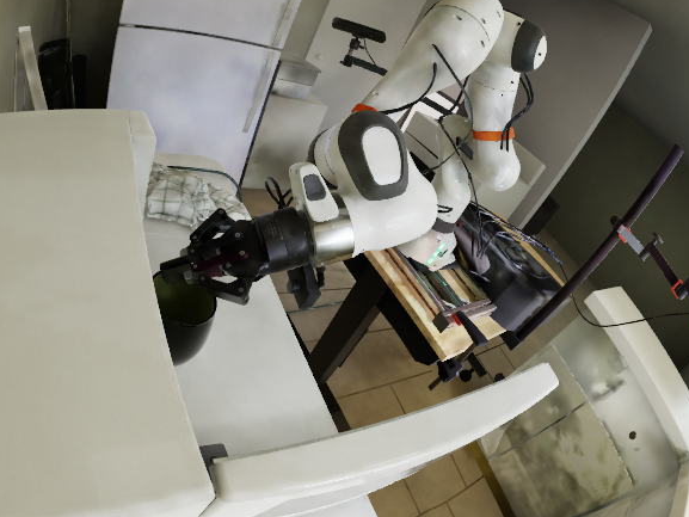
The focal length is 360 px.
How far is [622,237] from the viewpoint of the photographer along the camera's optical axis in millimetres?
725

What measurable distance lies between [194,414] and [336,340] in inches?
28.58

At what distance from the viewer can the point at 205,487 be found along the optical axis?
15.7 centimetres

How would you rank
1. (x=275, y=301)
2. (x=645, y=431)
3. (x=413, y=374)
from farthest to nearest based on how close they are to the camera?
(x=413, y=374)
(x=645, y=431)
(x=275, y=301)

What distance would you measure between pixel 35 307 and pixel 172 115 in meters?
1.496

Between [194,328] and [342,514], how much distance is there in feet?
1.179

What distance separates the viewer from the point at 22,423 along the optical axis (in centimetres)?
12.5

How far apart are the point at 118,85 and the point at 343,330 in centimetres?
133.6

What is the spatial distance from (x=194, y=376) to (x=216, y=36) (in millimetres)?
1398

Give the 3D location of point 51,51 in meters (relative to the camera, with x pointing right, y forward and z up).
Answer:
(-1.494, 1.220, 1.168)

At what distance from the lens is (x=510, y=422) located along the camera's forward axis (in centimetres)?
134.1

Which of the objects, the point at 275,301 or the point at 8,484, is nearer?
the point at 8,484

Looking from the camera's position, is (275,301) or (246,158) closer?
(275,301)

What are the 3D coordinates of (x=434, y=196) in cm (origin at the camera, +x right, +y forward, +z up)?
(11.6, 44.8, 8.0)

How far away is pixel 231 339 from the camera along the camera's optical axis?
0.593 metres

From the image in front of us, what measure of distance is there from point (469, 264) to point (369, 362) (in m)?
0.857

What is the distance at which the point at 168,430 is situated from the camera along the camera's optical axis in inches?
6.75

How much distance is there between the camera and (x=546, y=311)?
931mm

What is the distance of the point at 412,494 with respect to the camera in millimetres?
1250

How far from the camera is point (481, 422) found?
0.285 m

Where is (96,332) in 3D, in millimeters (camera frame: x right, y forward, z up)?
(-163, 191, -47)

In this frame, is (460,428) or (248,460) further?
(460,428)

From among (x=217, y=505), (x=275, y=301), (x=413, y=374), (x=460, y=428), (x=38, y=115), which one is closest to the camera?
(x=217, y=505)
